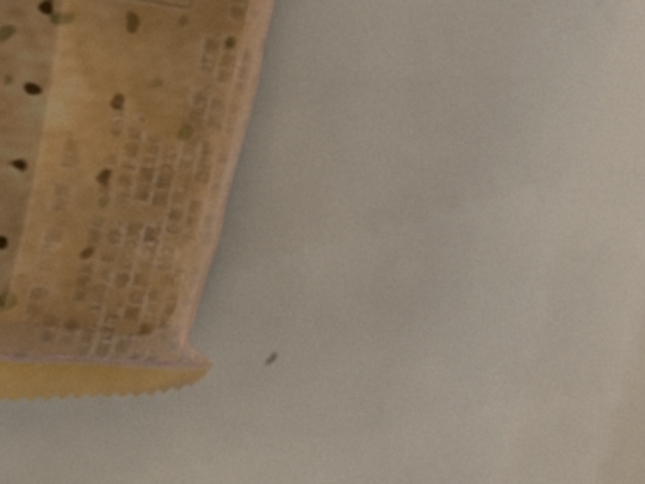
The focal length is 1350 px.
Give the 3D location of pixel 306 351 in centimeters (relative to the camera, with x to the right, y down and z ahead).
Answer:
(-0.2, 1.5, 18.9)

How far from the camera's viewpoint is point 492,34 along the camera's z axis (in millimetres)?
175

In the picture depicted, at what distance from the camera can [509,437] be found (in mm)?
200

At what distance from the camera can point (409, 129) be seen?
0.585 feet

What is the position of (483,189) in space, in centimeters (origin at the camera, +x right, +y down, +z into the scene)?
(2.2, -0.7, 18.3)

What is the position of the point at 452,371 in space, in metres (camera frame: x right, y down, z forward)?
(0.018, 0.018, 0.194)

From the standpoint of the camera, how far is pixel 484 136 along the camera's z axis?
180 millimetres

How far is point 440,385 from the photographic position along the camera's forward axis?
0.194 metres

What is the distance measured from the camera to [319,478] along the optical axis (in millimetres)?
198

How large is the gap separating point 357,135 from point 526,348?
4.1 centimetres

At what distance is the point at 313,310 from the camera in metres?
0.187

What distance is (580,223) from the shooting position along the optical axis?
0.187 m

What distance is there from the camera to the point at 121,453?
0.191m
